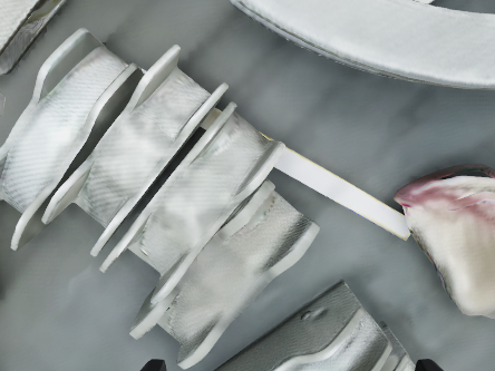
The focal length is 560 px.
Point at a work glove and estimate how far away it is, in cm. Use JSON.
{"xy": [488, 233], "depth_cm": 24.8}
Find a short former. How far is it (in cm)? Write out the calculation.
Position in the image: (235, 171)
Opposite edges: (147, 262), (256, 129)
Size in pixels = √((256 - 147)² + (262 - 129)²) = 172 px
True size ≈ 7.8 cm
Distance from the camera = focal length × true size / size in pixels = 560 × 7.8 / 172 = 25.4 cm
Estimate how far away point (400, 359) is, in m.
0.25
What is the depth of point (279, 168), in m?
0.27
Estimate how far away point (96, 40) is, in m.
0.23
